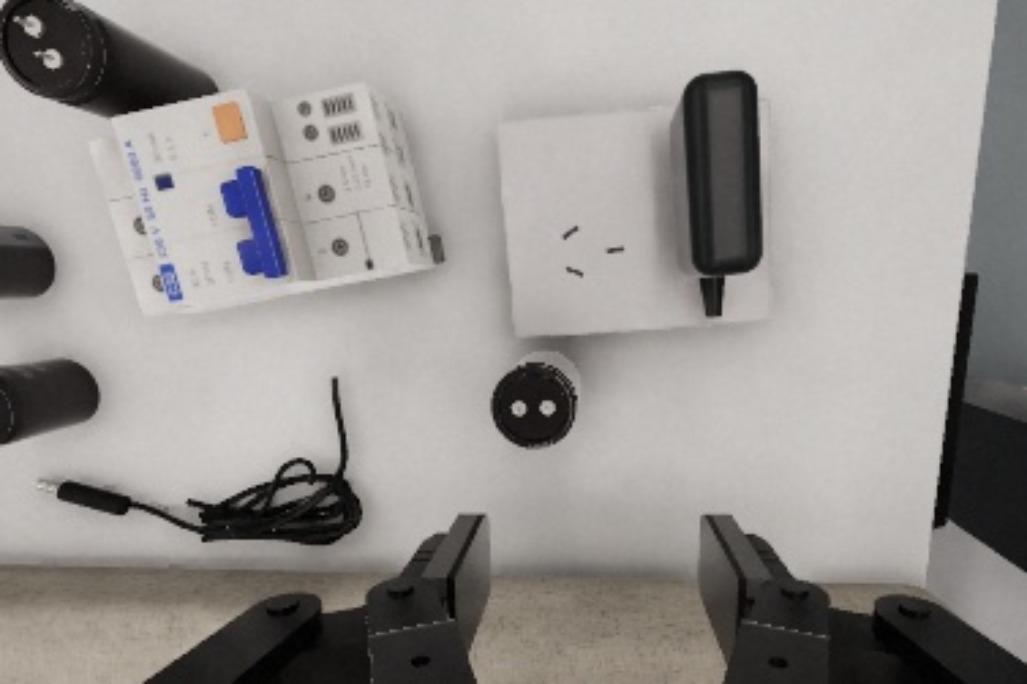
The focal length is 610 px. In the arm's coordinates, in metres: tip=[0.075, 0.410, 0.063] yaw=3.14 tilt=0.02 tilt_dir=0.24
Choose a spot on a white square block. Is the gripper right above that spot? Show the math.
White square block: pixel (644, 219)
Spot straight below the gripper: (598, 438)
Offset right in the picture ~ 0.017 m
Offset up in the picture ~ 0.088 m
Picture right, in the arm's axes = (cos(yaw), sin(yaw)) = (cos(3.14), sin(3.14)) = (-1.000, 0.002)
Picture up, in the arm's axes = (-sin(yaw), cos(yaw)) = (-0.002, -1.000)
Move = offset right * picture right + offset up * picture up = 0.017 * (-1.000, 0.002) + 0.088 * (-0.002, -1.000) = (-0.017, -0.088) m
Goal = tip + move = (0.075, 0.410) + (-0.017, -0.088) = (0.058, 0.322) m
Length of the move = sqrt((-0.017)**2 + (-0.088)**2) = 0.090 m
Lined up (within 0.02 m)? 0.090 >= 0.02, so no
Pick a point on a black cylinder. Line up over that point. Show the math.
Black cylinder: pixel (521, 418)
Spot straight below the gripper: (598, 438)
Offset right in the picture ~ -0.026 m
Offset up in the picture ~ 0.019 m
Picture right, in the arm's axes = (cos(yaw), sin(yaw)) = (cos(3.14), sin(3.14)) = (-1.000, 0.002)
Picture up, in the arm's axes = (-sin(yaw), cos(yaw)) = (-0.002, -1.000)
Move = offset right * picture right + offset up * picture up = -0.026 * (-1.000, 0.002) + 0.019 * (-0.002, -1.000) = (0.026, -0.019) m
Goal = tip + move = (0.075, 0.410) + (0.026, -0.019) = (0.101, 0.391) m
Length of the move = sqrt(0.026**2 + (-0.019)**2) = 0.032 m
Lined up before moving (within 0.02 m)? 0.032 >= 0.02, so no
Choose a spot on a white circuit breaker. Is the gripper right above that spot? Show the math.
White circuit breaker: pixel (224, 200)
Spot straight below the gripper: (598, 438)
Offset right in the picture ~ -0.117 m
Offset up in the picture ~ 0.091 m
Picture right, in the arm's axes = (cos(yaw), sin(yaw)) = (cos(3.14), sin(3.14)) = (-1.000, 0.002)
Picture up, in the arm's axes = (-sin(yaw), cos(yaw)) = (-0.002, -1.000)
Move = offset right * picture right + offset up * picture up = -0.117 * (-1.000, 0.002) + 0.091 * (-0.002, -1.000) = (0.117, -0.091) m
Goal = tip + move = (0.075, 0.410) + (0.117, -0.091) = (0.192, 0.319) m
Length of the move = sqrt(0.117**2 + (-0.091)**2) = 0.148 m
Lined up (within 0.02 m)? 0.148 >= 0.02, so no
